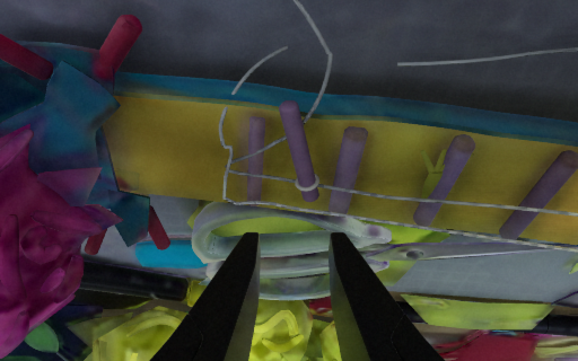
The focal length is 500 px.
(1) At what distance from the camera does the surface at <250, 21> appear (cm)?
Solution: 14.9
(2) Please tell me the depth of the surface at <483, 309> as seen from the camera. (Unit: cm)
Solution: 29.0
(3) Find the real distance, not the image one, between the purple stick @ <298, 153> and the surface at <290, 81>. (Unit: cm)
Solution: 3.2
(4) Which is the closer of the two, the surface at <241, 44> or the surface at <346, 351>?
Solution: surface at <346, 351>
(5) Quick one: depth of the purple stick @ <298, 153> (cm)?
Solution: 14.8
